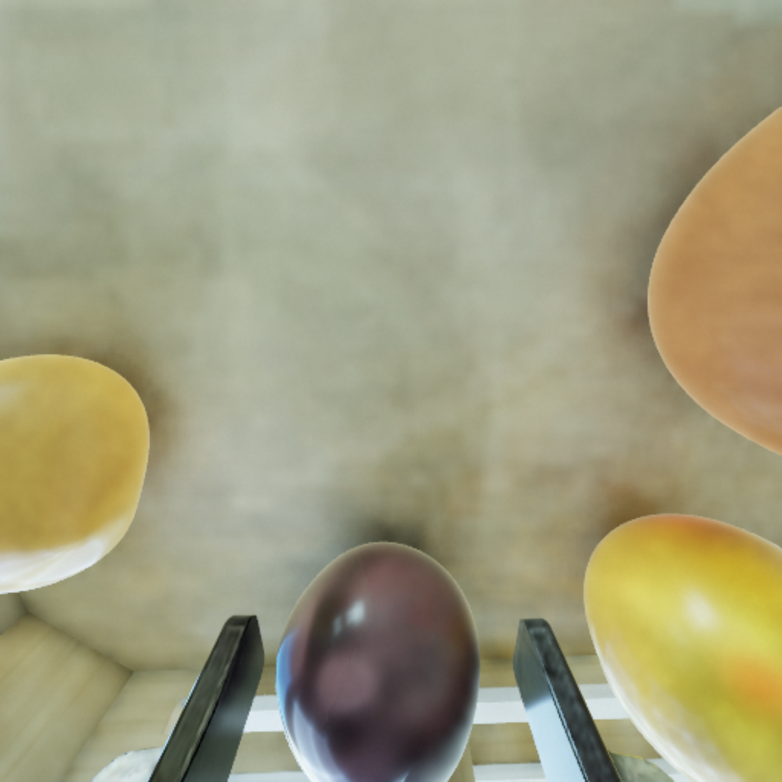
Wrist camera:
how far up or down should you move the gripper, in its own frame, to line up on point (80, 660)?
Down by 1.4 inches.
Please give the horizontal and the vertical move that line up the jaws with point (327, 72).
Left by 0.6 inches, then up by 5.5 inches.
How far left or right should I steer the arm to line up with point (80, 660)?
Left by 4.5 inches.
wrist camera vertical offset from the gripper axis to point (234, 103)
Up by 5.3 inches.
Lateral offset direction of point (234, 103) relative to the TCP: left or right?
Left.
